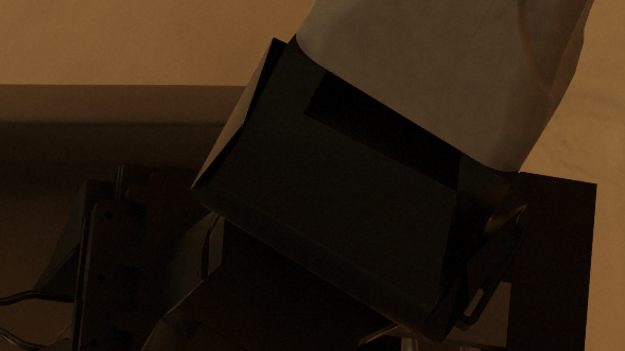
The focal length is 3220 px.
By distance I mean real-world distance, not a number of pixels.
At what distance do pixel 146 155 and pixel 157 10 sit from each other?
6.0 centimetres

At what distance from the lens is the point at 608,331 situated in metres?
1.080

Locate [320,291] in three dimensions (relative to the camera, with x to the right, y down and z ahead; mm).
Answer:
(2, 31, 863)

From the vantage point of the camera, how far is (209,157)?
859 millimetres

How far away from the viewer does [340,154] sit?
0.813 metres

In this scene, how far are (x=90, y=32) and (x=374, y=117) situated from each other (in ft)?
0.942

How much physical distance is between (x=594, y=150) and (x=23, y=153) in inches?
7.77

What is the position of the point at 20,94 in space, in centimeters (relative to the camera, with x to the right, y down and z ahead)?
(-9.7, -2.7, 107.6)

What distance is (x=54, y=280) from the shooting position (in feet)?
3.425

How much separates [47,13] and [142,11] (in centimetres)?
3.2

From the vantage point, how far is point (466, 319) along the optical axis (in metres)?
0.847

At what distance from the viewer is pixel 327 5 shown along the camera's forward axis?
79.6cm

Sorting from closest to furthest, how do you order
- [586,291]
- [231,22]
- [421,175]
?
[421,175]
[586,291]
[231,22]

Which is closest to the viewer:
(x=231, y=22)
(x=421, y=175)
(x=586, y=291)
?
(x=421, y=175)

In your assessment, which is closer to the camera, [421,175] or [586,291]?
[421,175]

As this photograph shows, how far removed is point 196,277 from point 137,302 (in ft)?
0.150

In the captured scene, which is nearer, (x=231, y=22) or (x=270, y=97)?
(x=270, y=97)

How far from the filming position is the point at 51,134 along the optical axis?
108.9cm

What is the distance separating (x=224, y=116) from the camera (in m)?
1.080

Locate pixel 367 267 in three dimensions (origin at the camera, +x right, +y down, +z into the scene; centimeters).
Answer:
(1.4, 2.4, 82.1)

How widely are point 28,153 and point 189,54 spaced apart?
0.238ft

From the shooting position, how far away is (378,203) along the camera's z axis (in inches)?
32.07
